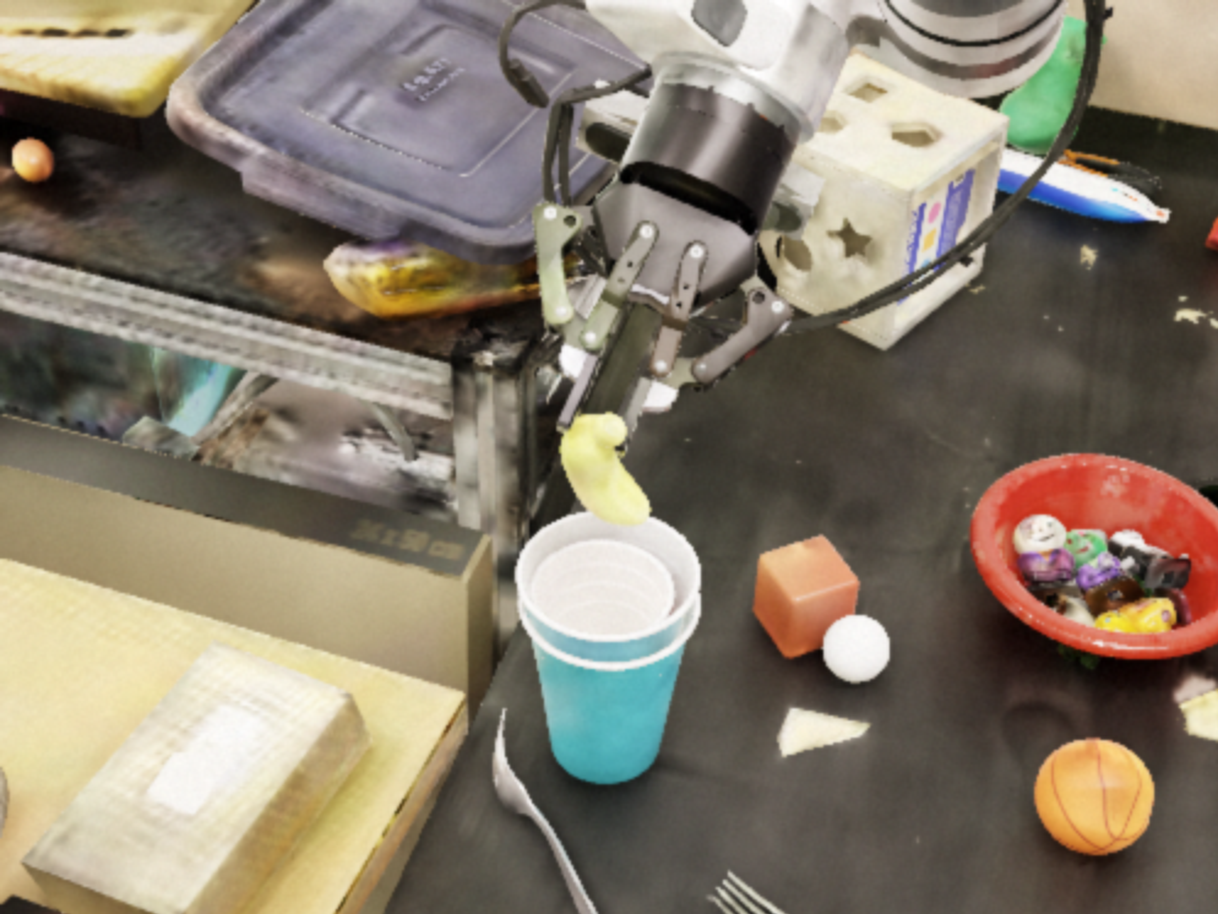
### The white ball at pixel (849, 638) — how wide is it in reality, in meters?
0.039 m

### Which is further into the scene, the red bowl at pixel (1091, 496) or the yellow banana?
the red bowl

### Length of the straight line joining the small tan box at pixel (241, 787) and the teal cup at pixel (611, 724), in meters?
0.191 m

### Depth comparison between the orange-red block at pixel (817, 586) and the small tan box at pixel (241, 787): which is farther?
the orange-red block

